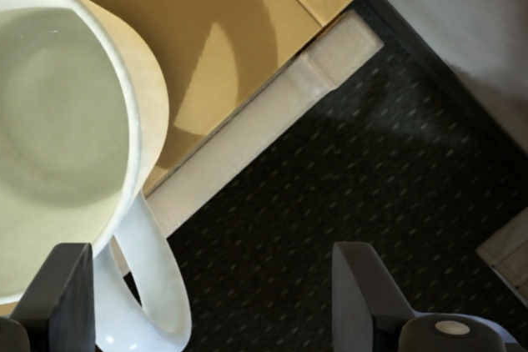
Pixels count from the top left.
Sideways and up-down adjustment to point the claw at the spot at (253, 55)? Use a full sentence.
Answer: To line the gripper up with the spot at (253, 55), it should move 1.6 centimetres right and 3.8 centimetres up.
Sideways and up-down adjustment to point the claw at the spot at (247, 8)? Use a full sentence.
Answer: To line the gripper up with the spot at (247, 8), it should move 1.4 centimetres right and 5.6 centimetres up.
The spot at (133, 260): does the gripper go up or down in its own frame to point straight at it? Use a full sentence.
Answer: In the end effector's frame, the vertical direction toward the spot at (133, 260) is down.
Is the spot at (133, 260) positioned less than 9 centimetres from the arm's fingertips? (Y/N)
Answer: N
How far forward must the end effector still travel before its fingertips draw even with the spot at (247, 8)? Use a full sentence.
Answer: The remaining forward travel before the fingers are even with the spot at (247, 8) is 14.9 centimetres.
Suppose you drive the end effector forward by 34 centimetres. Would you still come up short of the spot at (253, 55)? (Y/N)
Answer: N
